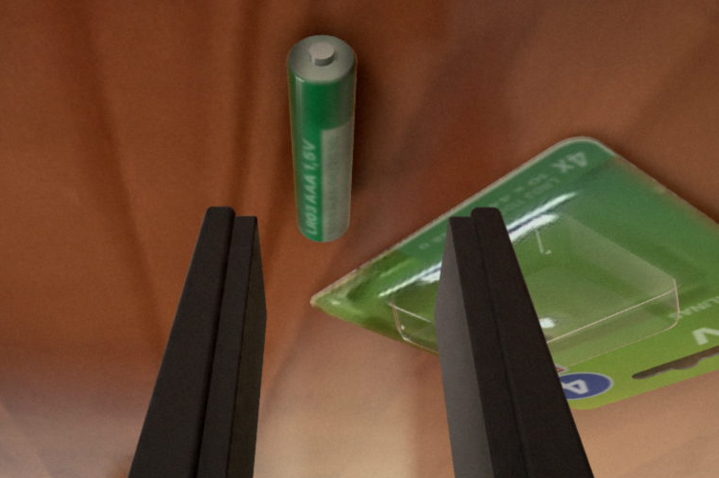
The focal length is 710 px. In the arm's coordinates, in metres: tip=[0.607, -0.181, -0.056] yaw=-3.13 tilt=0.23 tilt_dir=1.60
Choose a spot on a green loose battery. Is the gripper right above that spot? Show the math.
Green loose battery: at (326, 89)
Spot straight below the gripper: (348, 156)
Gap right in the picture ≈ -0.003 m
Gap up in the picture ≈ 0.019 m
Picture right, in the arm's axes = (cos(yaw), sin(yaw)) = (cos(-3.13), sin(-3.13)) = (-1.000, -0.012)
Picture up, in the arm's axes = (-sin(yaw), cos(yaw)) = (0.012, -1.000)
Move = gap right × picture right + gap up × picture up = -0.003 × (-1.000, -0.012) + 0.019 × (0.012, -1.000) = (0.003, -0.019) m
Target = tip + move = (0.607, -0.181) + (0.003, -0.019) = (0.610, -0.200) m
Distance to move = √(0.003² + (-0.019)²) = 0.019 m
Lined up (within 0.02 m)? 0.019 < 0.02, so yes
